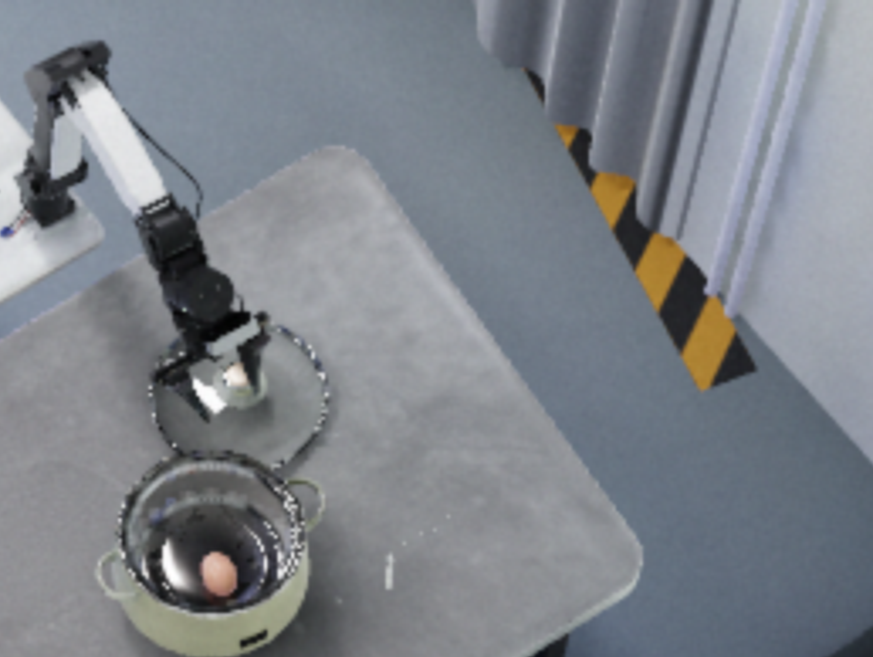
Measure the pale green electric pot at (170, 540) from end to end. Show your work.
Real span ~ 26.6 cm
Opposite edges: (175, 649), (246, 455)
Span in the image = sqrt((246 - 175)**2 + (649 - 455)**2) = 207 px
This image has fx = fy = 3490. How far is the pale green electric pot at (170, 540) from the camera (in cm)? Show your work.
Distance = focal length * real span / span in the image = 3490 * 26.6 / 207 = 448.5 cm
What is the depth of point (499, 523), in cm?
453.8
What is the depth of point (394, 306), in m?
4.688
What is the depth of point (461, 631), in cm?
447.4
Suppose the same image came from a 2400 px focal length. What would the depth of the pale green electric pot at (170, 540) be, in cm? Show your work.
Distance = focal length * real span / span in the image = 2400 * 26.6 / 207 = 308.4 cm
